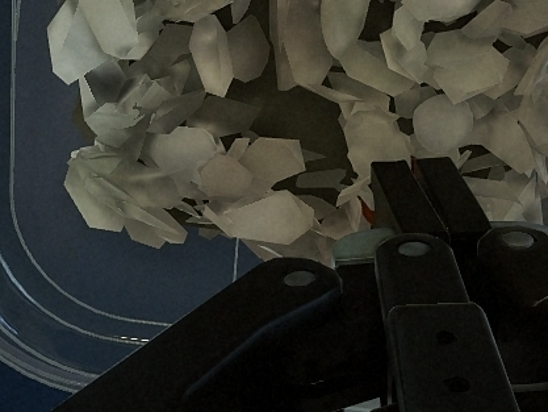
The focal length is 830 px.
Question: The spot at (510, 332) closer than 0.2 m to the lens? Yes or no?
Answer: yes

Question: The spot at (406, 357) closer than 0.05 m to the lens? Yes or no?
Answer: no

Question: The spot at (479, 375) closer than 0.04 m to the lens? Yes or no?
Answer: no

